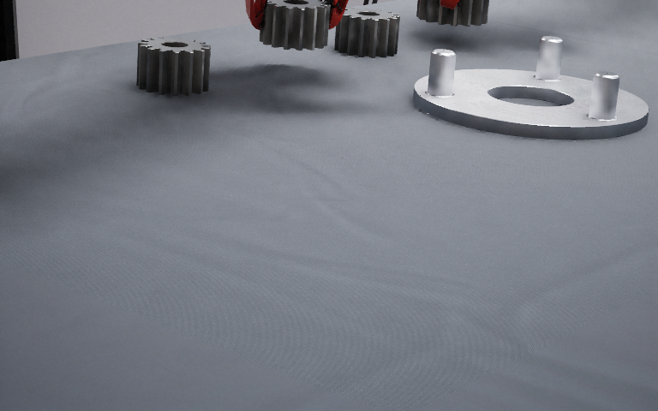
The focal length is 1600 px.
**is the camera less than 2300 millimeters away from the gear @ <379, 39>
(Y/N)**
Y

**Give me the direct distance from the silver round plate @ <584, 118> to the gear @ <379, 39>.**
about 198 millimeters

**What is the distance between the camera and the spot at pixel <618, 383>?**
about 562 millimeters

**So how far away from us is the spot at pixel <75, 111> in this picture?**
about 865 millimeters

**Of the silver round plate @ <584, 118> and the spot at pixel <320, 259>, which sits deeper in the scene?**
the silver round plate @ <584, 118>

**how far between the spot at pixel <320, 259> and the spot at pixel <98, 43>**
about 2132 millimeters

